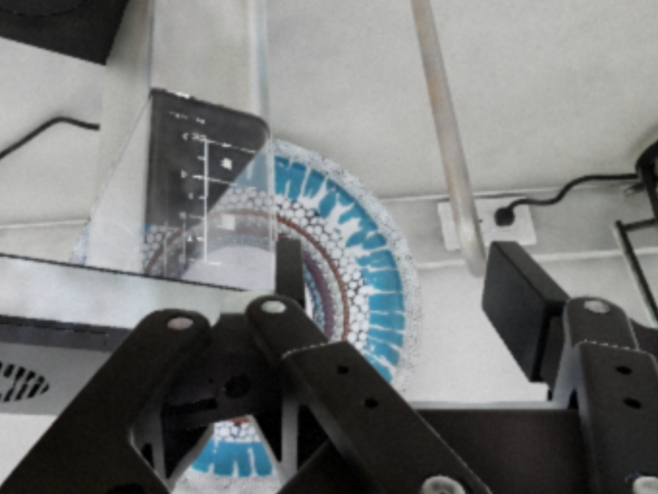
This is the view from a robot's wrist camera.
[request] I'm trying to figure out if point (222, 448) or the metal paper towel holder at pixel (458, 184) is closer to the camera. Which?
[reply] The metal paper towel holder at pixel (458, 184).
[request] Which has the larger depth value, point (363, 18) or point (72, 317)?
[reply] Point (363, 18).
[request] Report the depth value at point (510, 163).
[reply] 32.5 inches.
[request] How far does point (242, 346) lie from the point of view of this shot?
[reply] 4.7 inches.
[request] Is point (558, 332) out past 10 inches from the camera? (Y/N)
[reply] N.
